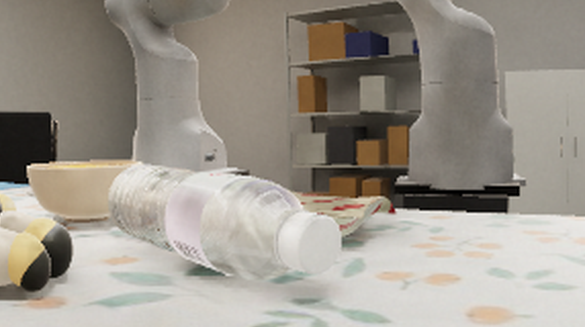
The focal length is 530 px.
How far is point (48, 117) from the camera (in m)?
1.67
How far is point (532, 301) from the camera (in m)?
0.22
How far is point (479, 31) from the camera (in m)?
0.63
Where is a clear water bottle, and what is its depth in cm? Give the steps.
Pixel: (199, 203)
Edges: (191, 259), (214, 171)
Size in pixels = sqrt((214 - 191)^2 + (259 - 171)^2) = 91 px
Actual size ≈ 5.5 cm
Depth = focal length * actual size / size in pixels = 530 * 5.5 / 91 = 32.0 cm
